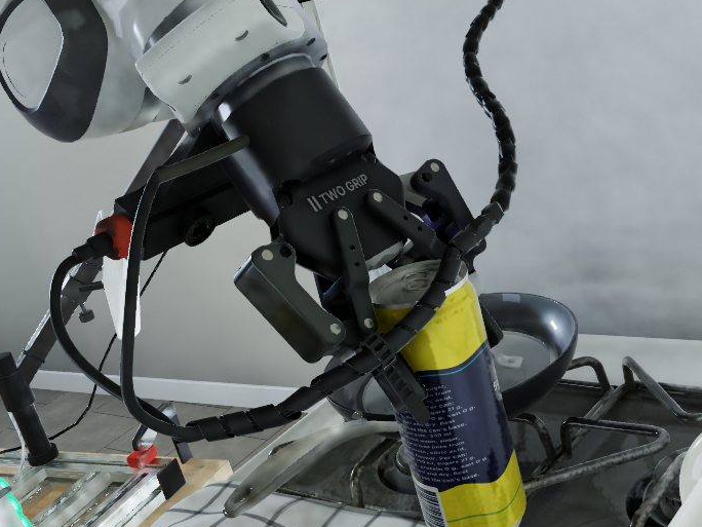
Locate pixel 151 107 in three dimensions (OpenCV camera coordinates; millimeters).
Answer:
(-118, -93, 573)

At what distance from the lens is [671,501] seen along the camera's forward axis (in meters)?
0.636

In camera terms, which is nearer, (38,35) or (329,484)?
(38,35)

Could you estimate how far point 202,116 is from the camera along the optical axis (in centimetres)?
48.8

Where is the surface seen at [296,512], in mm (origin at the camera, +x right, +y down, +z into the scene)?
(-42, 189, 733)

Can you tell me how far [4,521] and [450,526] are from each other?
71.8 centimetres

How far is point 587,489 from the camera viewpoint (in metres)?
0.706

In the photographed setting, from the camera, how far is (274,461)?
596mm

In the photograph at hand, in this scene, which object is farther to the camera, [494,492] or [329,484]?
[329,484]

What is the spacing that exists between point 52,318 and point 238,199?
13.5 centimetres

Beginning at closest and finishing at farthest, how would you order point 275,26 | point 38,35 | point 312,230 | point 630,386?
point 275,26 → point 312,230 → point 38,35 → point 630,386

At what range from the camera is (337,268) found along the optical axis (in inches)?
18.88

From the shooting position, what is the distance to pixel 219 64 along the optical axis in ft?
1.447

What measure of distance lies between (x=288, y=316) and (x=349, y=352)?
34mm

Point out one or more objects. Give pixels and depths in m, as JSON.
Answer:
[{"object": "frying pan", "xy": [271, 478], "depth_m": 0.578}, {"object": "grate", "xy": [661, 390], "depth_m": 0.705}]

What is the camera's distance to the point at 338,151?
475 millimetres

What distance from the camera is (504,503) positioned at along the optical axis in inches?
19.55

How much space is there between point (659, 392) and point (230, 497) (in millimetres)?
331
